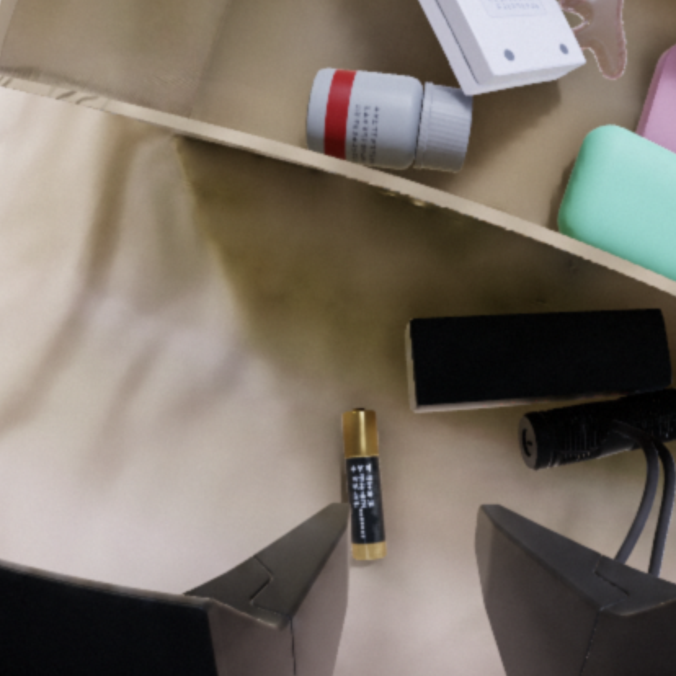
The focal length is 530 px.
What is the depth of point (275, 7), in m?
0.17
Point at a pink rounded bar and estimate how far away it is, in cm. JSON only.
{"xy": [673, 90], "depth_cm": 14.8}
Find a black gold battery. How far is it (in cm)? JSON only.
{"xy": [366, 461], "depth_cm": 14.9}
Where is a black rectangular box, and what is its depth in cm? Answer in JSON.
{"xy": [435, 348], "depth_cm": 14.9}
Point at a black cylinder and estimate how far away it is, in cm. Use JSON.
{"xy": [631, 417], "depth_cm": 15.0}
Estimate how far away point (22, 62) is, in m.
0.09
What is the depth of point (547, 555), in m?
0.07
